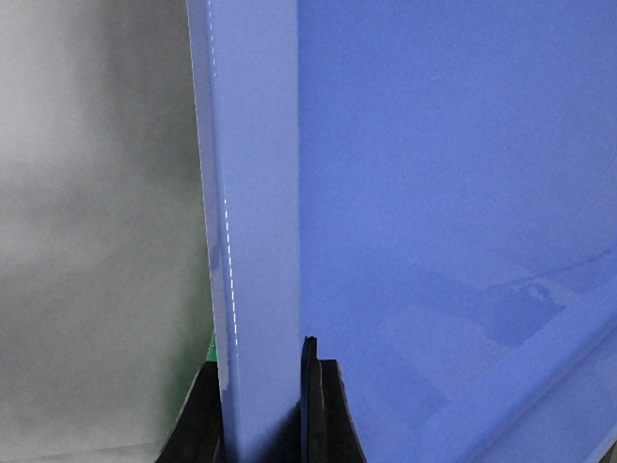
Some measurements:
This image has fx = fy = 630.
Between point (413, 286) and point (40, 365), the more distant from the lens is point (40, 365).
Along the camera's viewing axis, point (553, 196) is 209 millimetres out.
As the crow flies, point (40, 365) to point (97, 49) is 117 millimetres.
From the camera's viewpoint, the closer of point (277, 183) and point (97, 49) is point (277, 183).
The vector from point (560, 23) to point (90, 407) has a length of 219 millimetres.
The distance from point (553, 196) to point (413, 286) is 74 millimetres.
Of point (560, 23) and point (90, 407), the camera is closer to point (560, 23).
